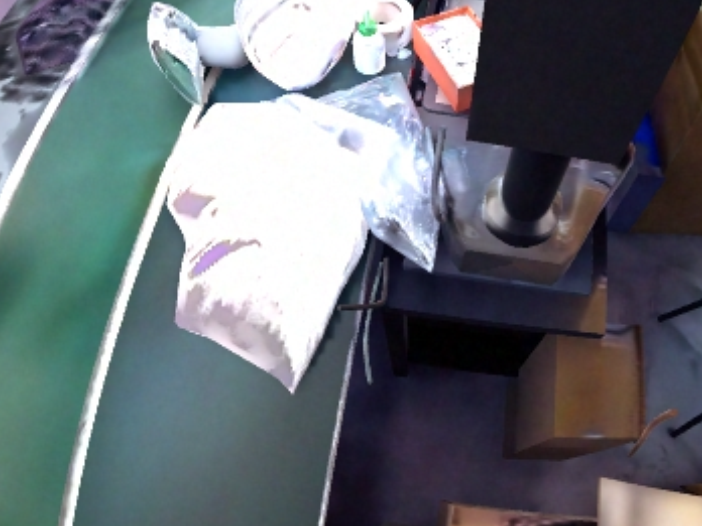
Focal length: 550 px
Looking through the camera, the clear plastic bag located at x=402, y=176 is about 90 cm away.
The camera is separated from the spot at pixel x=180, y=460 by 80 cm.
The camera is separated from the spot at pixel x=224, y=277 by 88 cm.
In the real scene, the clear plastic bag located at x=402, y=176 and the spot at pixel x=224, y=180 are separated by 30 cm, point to point.
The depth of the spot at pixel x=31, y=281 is 95 cm.
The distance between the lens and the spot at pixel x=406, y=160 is 92 cm.
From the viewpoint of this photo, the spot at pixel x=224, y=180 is 92 cm away.
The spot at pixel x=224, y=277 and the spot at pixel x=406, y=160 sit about 36 cm from each other.
